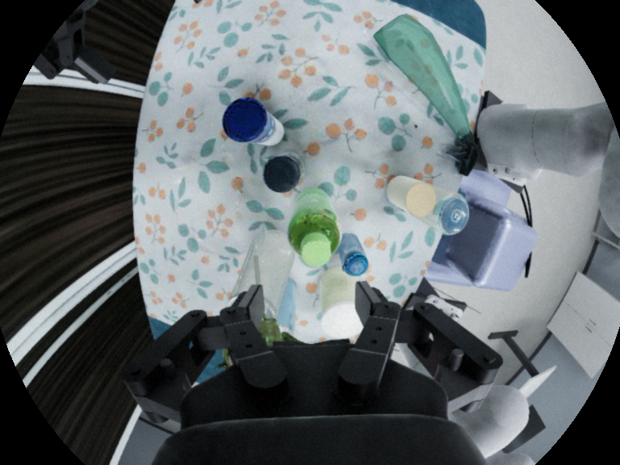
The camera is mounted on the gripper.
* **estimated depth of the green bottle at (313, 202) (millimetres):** 270
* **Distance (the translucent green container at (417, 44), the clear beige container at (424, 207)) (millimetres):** 255
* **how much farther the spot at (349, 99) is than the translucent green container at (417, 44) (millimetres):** 114
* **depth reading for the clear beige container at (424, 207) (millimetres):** 257
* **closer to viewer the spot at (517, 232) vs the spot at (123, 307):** spot at (517, 232)
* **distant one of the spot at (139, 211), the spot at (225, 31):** spot at (139, 211)
